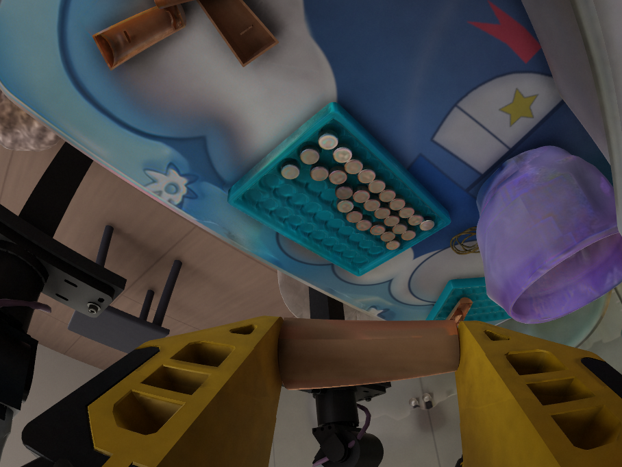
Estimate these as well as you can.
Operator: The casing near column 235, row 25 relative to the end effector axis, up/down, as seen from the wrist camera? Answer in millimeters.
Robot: up: 84 mm
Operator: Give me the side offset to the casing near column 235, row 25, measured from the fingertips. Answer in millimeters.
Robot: left: 68 mm
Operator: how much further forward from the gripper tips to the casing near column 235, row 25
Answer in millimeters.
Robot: 104 mm
